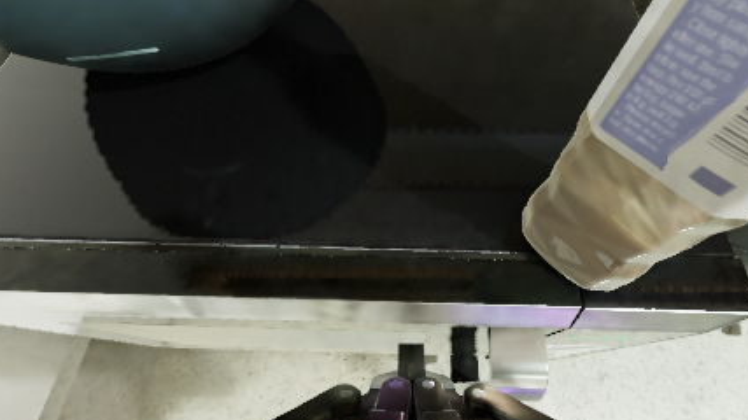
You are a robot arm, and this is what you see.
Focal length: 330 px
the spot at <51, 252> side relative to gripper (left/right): left
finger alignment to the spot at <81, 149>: left by 8 inches, up by 5 inches
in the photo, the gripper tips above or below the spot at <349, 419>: above
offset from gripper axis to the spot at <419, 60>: right by 0 inches, up by 7 inches
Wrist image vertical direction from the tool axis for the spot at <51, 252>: up
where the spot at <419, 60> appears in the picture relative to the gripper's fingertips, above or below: above
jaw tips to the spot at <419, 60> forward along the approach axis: 3 inches
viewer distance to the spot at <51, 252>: 7 inches
